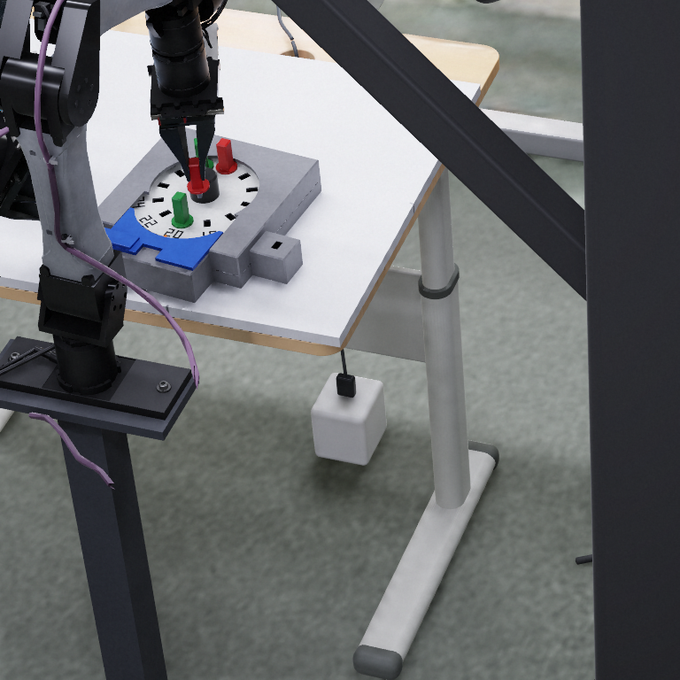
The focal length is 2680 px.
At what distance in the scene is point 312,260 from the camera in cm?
301.7

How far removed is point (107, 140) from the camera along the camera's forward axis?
3228 mm

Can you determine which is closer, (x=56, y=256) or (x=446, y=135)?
(x=446, y=135)

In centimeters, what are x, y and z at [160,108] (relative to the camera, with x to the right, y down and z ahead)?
(-19.5, -25.1, 290.4)

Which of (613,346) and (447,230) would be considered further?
(447,230)

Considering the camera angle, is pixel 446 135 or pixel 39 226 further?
pixel 39 226

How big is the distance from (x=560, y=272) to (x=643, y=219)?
9.9 cm

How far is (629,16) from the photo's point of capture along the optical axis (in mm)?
1475

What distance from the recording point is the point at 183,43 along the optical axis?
286.3 cm

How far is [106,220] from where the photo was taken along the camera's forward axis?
9.931ft

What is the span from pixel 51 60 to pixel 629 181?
3.891 ft

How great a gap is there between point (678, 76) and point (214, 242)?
1.53 m

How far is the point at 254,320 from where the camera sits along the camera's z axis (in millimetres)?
2943

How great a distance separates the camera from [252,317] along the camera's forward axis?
294.8 cm

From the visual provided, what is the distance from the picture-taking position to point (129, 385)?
2.86m

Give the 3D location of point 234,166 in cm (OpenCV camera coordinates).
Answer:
(-12.3, -20.2, 310.0)

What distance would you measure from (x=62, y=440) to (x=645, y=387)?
1.36 meters
